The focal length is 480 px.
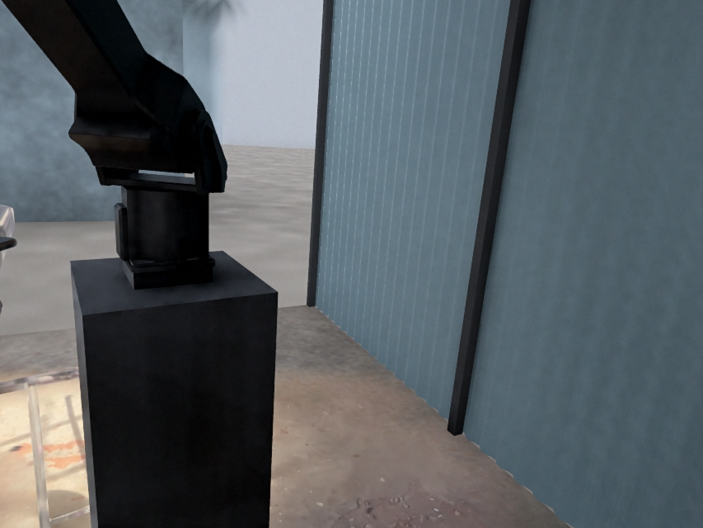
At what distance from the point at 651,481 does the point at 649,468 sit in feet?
0.100

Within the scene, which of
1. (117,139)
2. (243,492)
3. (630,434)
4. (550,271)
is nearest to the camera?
(117,139)

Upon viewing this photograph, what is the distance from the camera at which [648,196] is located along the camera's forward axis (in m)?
1.105

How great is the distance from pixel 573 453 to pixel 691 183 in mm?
737

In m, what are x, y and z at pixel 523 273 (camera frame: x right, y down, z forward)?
(0.505, 0.028, 1.432)

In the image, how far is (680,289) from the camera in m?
1.048

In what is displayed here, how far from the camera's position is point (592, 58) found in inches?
47.47

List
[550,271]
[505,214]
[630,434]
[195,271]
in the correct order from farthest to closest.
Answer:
[505,214], [550,271], [630,434], [195,271]

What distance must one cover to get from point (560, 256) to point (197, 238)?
114.4 centimetres

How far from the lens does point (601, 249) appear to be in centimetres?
121.0

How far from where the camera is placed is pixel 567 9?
1254 millimetres

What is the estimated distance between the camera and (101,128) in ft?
0.993

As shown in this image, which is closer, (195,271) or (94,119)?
(94,119)

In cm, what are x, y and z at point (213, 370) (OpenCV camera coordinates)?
(-10.8, 8.3, 37.2)

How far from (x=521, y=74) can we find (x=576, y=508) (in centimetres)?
121.2

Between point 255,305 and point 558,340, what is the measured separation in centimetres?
117.0

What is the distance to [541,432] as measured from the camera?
4.628 feet

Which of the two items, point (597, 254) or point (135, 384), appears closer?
point (135, 384)

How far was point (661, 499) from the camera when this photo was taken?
1.108 m

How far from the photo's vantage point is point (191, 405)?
0.370 metres

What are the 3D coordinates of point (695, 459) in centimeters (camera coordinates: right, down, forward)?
(73.1, 41.5, 104.8)

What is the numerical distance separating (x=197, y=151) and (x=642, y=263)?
1104mm

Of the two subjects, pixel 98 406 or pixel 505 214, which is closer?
pixel 98 406
